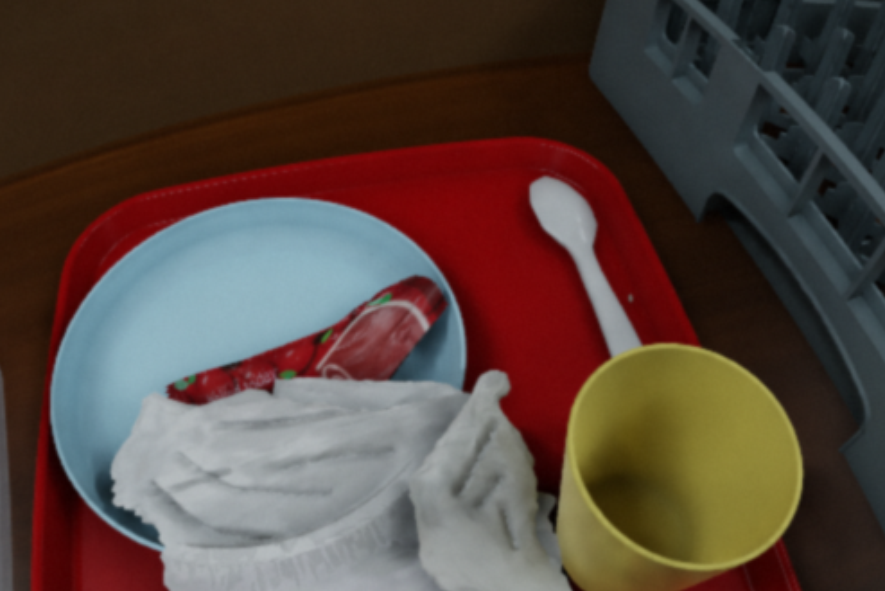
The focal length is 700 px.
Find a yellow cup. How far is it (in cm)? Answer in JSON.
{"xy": [695, 439], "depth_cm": 24.8}
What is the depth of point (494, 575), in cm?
24.4
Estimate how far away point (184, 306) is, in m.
0.323
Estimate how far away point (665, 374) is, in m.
0.230
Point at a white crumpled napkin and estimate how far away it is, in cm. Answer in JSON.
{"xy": [464, 473], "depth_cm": 25.0}
